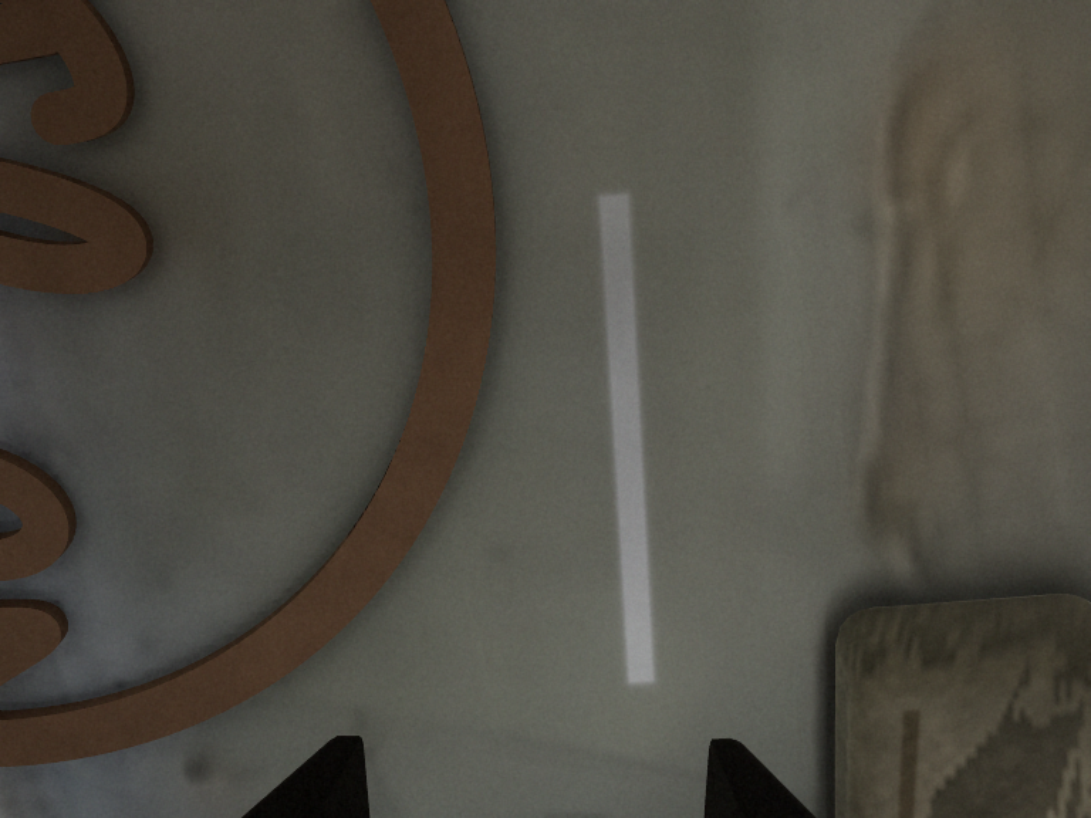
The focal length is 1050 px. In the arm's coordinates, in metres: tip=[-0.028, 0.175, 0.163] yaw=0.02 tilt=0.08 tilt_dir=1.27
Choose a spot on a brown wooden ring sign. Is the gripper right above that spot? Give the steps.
Brown wooden ring sign: at (456, 333)
Spot straight below the gripper: (534, 524)
Offset right in the picture ≈ -0.012 m
Offset up in the picture ≈ 0.034 m
Picture right, in the arm's axes = (cos(yaw), sin(yaw)) = (cos(0.02), sin(0.02)) = (1.000, 0.020)
Picture up, in the arm's axes = (-sin(yaw), cos(yaw)) = (-0.020, 1.000)
Move = offset right × picture right + offset up × picture up = -0.012 × (1.000, 0.020) + 0.034 × (-0.020, 1.000) = (-0.013, 0.034) m
Target = tip + move = (-0.028, 0.175) + (-0.013, 0.034) = (-0.041, 0.209) m
Length of the move = √((-0.013)² + 0.034²) = 0.036 m
Lined up (within 0.02 m)? 0.036 ≥ 0.02, so no
